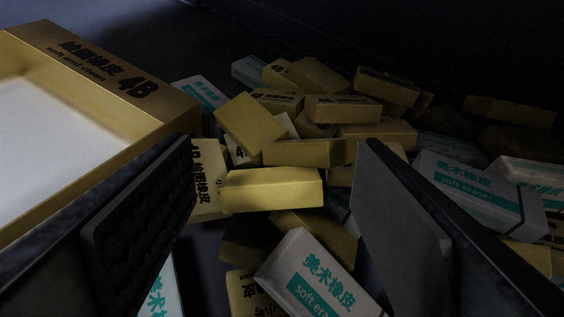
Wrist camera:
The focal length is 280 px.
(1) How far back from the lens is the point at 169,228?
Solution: Seen from the camera, the point at 169,228 lies at a depth of 7.2 cm.
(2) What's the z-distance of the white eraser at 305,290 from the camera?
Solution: Relative to the camera, the white eraser at 305,290 sits at a depth of 8.8 cm.
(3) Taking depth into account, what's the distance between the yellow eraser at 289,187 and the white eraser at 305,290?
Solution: The real-world distance between the yellow eraser at 289,187 and the white eraser at 305,290 is approximately 3.3 cm.
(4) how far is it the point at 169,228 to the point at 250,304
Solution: As the crow flies, the point at 169,228 to the point at 250,304 is 4.5 cm.
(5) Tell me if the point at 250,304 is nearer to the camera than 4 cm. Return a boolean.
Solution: false
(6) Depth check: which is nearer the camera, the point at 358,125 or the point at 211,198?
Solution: Of the point at 358,125 and the point at 211,198, the shallower in depth is the point at 211,198.
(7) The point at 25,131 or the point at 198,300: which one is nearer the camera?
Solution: The point at 25,131 and the point at 198,300 differ in depth, and the closer of them is the point at 198,300.
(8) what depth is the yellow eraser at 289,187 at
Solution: The range from the camera to the yellow eraser at 289,187 is 9.8 cm.
